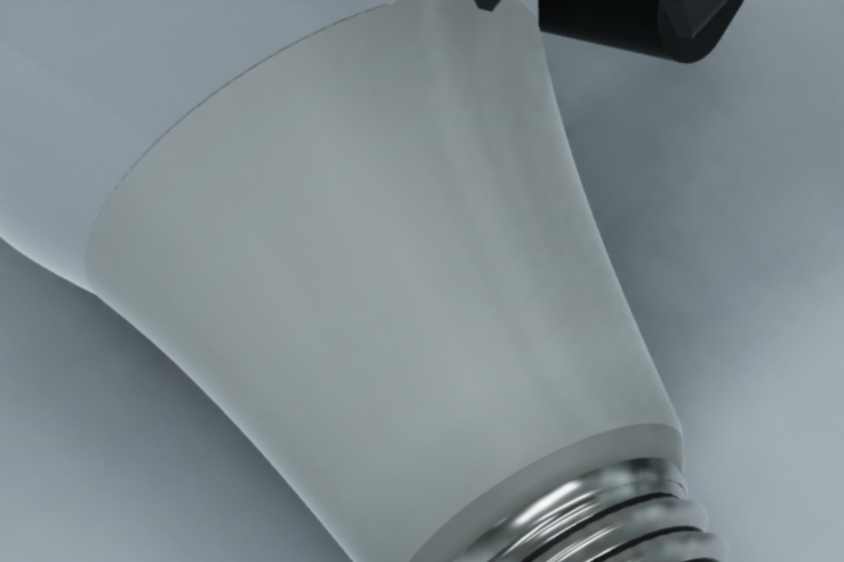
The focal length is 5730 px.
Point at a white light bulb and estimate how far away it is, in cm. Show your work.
Location: (485, 492)
Endpoints: (245, 433), (562, 123)
Span in the image = √((562 - 245)² + (433 - 123)²) = 443 px
Physical span ≈ 4.0 cm
Depth = focal length × physical span / span in the image = 5730 × 4.0 / 443 = 51.7 cm
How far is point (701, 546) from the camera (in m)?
0.50
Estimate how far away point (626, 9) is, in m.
0.54
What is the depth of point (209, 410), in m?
0.56
